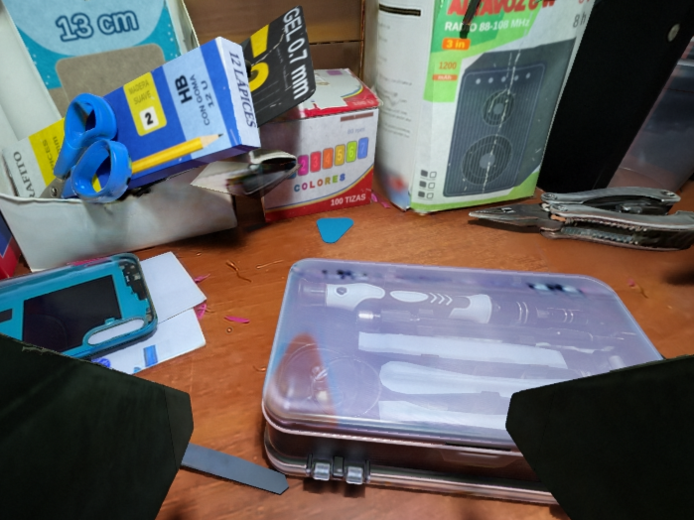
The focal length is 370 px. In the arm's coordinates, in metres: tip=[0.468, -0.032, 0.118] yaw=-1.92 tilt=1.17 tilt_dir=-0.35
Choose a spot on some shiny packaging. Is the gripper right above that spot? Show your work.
Shiny packaging: at (255, 180)
Going straight down, the gripper lands at: (339, 475)
Offset right in the image ≈ -0.046 m
Offset up in the image ≈ 0.159 m
Image right, in the arm's axes = (cos(yaw), sin(yaw)) = (cos(-1.92), sin(-1.92)) = (-0.342, -0.940)
Image up, in the arm's axes = (-sin(yaw), cos(yaw)) = (0.940, -0.342)
Move = offset right × image right + offset up × image up = -0.046 × (-0.342, -0.940) + 0.159 × (0.940, -0.342) = (0.165, -0.011) m
Goal = tip + move = (0.468, -0.032) + (0.165, -0.011) = (0.633, -0.043) m
Length of the move = √(0.165² + (-0.011)²) = 0.165 m
Lined up (within 0.02 m)? 0.165 ≥ 0.02, so no
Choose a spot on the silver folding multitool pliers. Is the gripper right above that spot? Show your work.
Silver folding multitool pliers: at (615, 225)
Going straight down, the gripper lands at: (339, 475)
Offset right in the image ≈ 0.203 m
Offset up in the image ≈ 0.167 m
Image right, in the arm's axes = (cos(yaw), sin(yaw)) = (cos(-1.92), sin(-1.92)) = (-0.342, -0.940)
Image up, in the arm's axes = (-sin(yaw), cos(yaw)) = (0.940, -0.342)
Move = offset right × image right + offset up × image up = 0.203 × (-0.342, -0.940) + 0.167 × (0.940, -0.342) = (0.088, -0.248) m
Goal = tip + move = (0.468, -0.032) + (0.088, -0.248) = (0.556, -0.280) m
Length of the move = √(0.088² + (-0.248)²) = 0.263 m
Lined up (within 0.02 m)? 0.263 ≥ 0.02, so no
